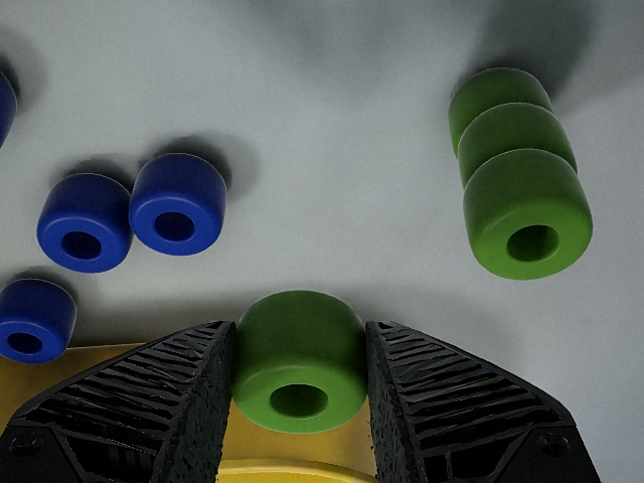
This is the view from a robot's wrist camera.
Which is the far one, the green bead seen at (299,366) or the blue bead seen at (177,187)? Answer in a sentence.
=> That would be the blue bead.
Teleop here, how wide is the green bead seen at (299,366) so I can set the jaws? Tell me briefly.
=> Approximately 27 mm.
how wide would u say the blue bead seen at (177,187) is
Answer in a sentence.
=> It's about 27 mm across.
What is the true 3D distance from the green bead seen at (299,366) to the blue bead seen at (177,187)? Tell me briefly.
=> Around 89 mm, point to point.
